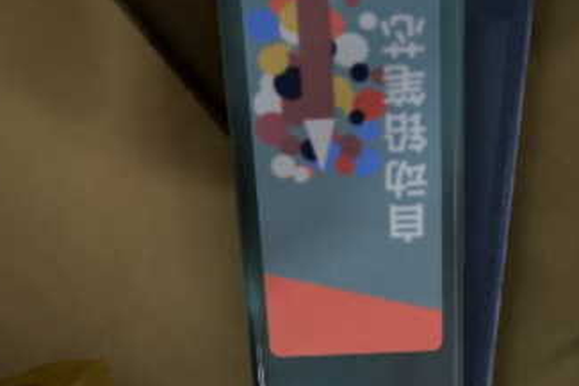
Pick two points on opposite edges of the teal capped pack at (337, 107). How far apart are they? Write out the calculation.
Actual size ~ 3.0 cm
Endpoints: (228, 107), (462, 107)
Apparent size = 462 - 228 = 234 px
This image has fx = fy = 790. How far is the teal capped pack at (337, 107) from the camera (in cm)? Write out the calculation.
Distance = focal length * actual size / apparent size = 790 * 3.0 / 234 = 10.1 cm
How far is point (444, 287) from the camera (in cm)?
10.8
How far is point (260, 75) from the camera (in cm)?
9.8
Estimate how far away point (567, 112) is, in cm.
12.1
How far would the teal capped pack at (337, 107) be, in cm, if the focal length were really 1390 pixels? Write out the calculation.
Distance = focal length * actual size / apparent size = 1390 * 3.0 / 234 = 17.8 cm
